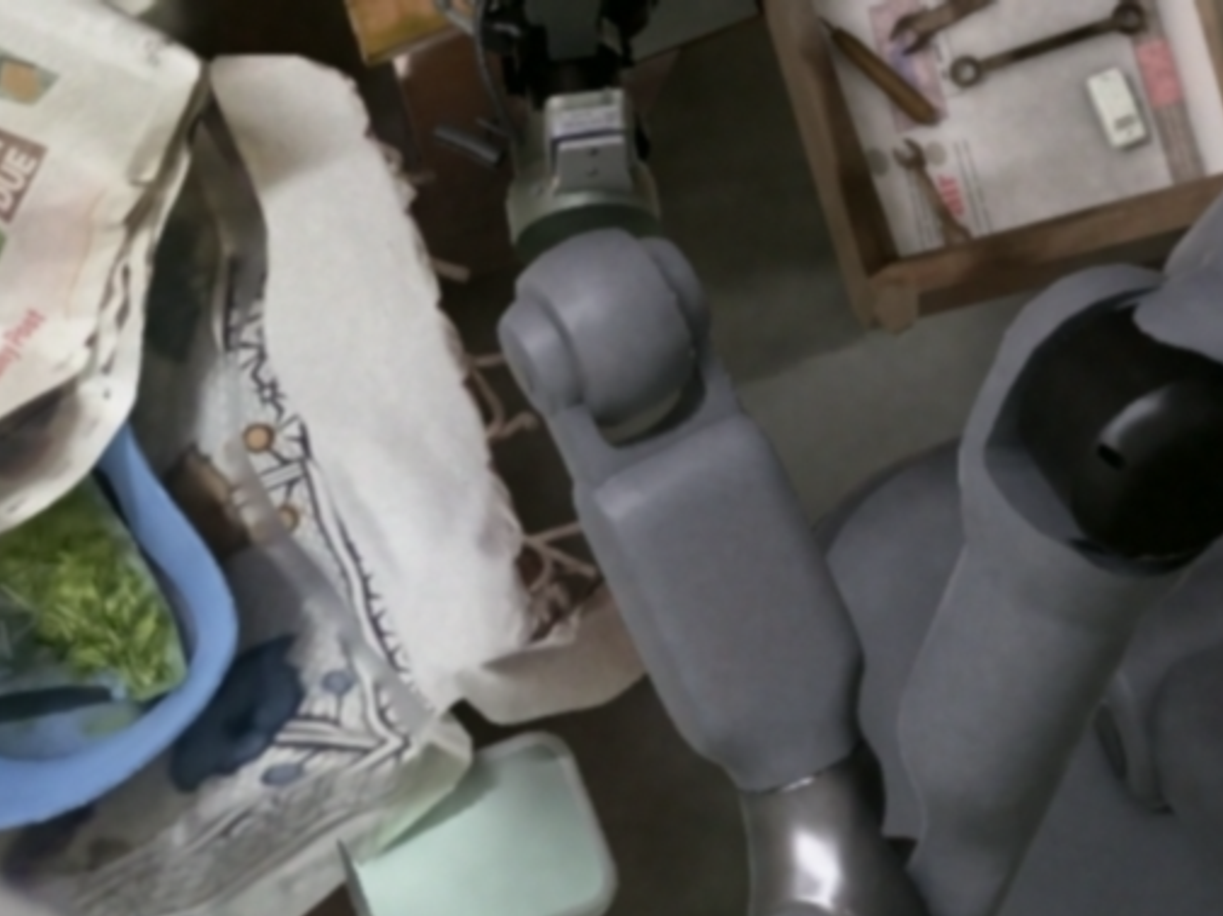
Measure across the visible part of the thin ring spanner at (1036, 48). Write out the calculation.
Physical size ~ 13.3 cm
Opposite edges: (949, 78), (1145, 13)
Size in pixels = sqrt((1145 - 949)**2 + (78 - 13)**2) = 206 px
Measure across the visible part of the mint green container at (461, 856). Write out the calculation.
Physical size ~ 17.5 cm
Opposite edges: (356, 909), (597, 816)
Size in pixels = sqrt((597 - 356)**2 + (909 - 816)**2) = 258 px
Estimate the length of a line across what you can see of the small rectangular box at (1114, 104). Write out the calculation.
Physical size ~ 4.9 cm
Opposite edges: (1101, 73), (1130, 142)
Size in pixels = sqrt((1130 - 1101)**2 + (142 - 73)**2) = 75 px
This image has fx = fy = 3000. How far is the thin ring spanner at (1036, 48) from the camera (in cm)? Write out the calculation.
Depth = focal length * physical size / size in pixels = 3000 * 13.3 / 206 = 193.7 cm
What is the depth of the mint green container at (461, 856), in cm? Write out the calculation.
Depth = focal length * physical size / size in pixels = 3000 * 17.5 / 258 = 203.5 cm
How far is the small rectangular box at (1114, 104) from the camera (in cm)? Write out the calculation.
Depth = focal length * physical size / size in pixels = 3000 * 4.9 / 75 = 196.0 cm
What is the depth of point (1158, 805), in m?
2.188
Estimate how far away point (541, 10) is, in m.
1.515
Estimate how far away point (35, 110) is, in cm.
193.2
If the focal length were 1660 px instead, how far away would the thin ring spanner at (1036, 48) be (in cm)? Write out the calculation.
Depth = focal length * physical size / size in pixels = 1660 * 13.3 / 206 = 107.2 cm
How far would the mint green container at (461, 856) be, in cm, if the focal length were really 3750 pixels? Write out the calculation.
Depth = focal length * physical size / size in pixels = 3750 * 17.5 / 258 = 254.4 cm
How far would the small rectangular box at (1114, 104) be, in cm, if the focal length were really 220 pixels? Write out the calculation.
Depth = focal length * physical size / size in pixels = 220 * 4.9 / 75 = 14.4 cm
